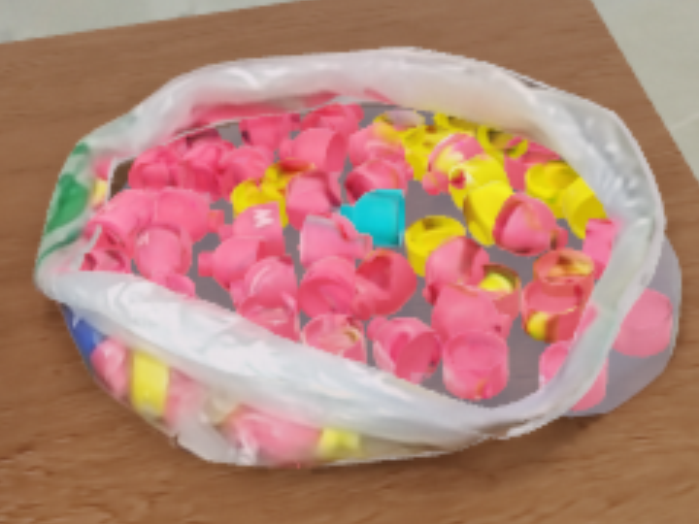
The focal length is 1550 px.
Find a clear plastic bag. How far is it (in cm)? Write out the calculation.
Pixel: (184, 359)
Edges: (35, 283), (663, 231)
Span in pixels = √((663 - 35)² + (283 - 231)²) = 630 px
Actual span ≈ 28.7 cm
Depth = focal length × actual span / span in pixels = 1550 × 28.7 / 630 = 70.6 cm
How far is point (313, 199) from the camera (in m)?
0.762
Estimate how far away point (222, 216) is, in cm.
77.1
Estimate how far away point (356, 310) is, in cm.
70.6
